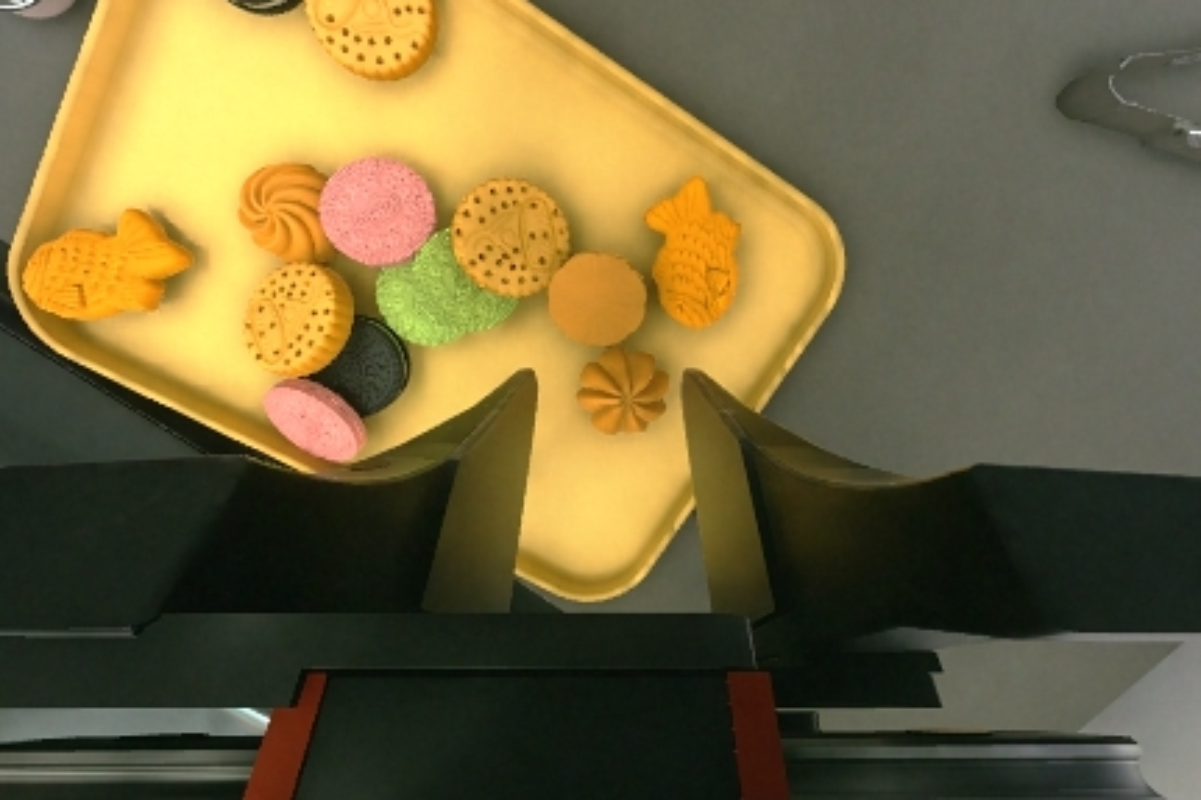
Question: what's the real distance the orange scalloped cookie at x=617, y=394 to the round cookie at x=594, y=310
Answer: The distance is about 39 mm.

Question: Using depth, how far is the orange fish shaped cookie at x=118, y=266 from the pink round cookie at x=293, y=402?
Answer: Roughly 86 mm.

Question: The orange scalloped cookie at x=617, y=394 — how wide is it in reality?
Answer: It's about 40 mm across.

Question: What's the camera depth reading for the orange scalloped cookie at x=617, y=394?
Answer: It's about 212 mm away.

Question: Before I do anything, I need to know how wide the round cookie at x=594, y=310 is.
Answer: Around 41 mm, I'd say.

